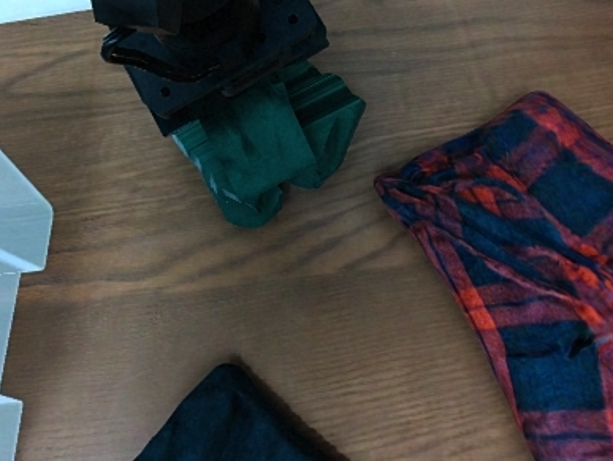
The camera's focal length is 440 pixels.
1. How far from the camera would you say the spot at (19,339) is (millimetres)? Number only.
339
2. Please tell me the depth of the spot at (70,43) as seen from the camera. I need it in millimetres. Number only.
467
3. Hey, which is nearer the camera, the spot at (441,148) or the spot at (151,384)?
spot at (151,384)
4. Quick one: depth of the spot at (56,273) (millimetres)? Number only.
360
